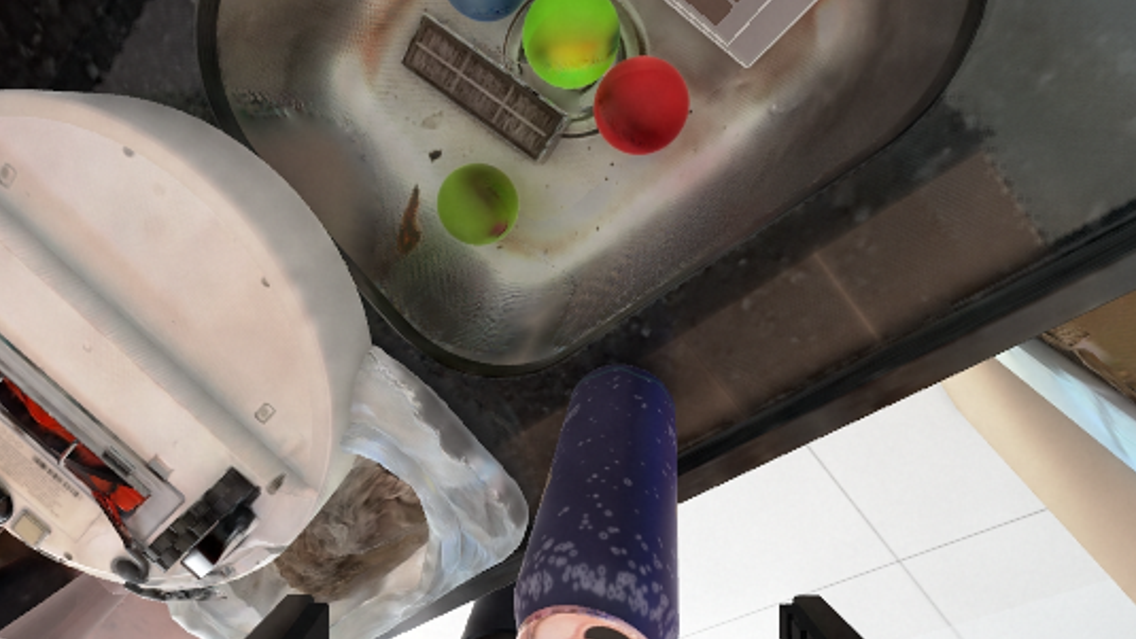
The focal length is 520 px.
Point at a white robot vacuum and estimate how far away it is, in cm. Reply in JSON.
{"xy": [105, 215], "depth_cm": 29.9}
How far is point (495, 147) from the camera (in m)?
0.461
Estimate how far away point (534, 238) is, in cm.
47.9
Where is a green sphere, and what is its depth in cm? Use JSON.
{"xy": [489, 215], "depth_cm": 41.1}
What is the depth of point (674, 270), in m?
0.328
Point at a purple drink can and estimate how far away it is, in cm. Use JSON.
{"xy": [625, 570], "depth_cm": 19.2}
